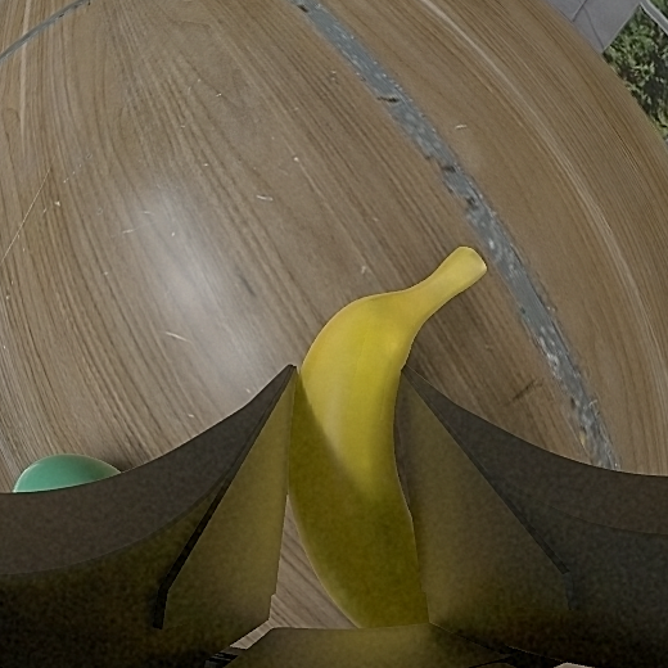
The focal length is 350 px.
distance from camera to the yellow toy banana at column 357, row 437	9.2 cm
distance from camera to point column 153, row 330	17.4 cm
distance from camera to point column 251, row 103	18.0 cm
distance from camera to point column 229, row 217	17.8 cm
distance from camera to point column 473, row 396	18.5 cm
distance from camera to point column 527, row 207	18.9 cm
